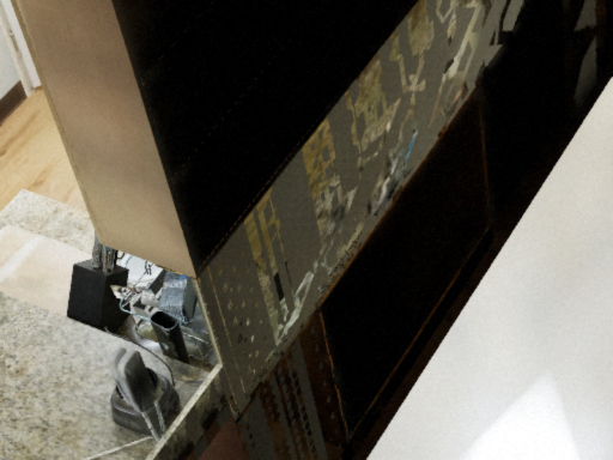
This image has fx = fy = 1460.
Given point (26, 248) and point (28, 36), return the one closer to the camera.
point (28, 36)
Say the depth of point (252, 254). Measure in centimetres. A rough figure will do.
402
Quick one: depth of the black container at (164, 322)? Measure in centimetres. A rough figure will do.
427
